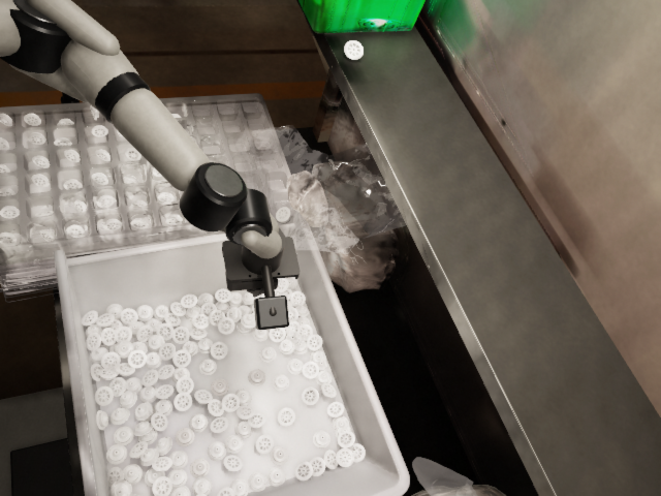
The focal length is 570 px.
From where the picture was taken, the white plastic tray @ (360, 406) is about 87.5 cm away.
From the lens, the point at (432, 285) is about 97.8 cm away.
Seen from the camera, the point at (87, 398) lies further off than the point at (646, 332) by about 15.3 cm.
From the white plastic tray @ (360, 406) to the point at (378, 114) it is 43.5 cm.
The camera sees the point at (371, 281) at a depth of 102.2 cm.
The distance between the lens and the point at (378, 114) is 75.6 cm.
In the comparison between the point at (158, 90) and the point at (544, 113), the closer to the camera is the point at (544, 113).
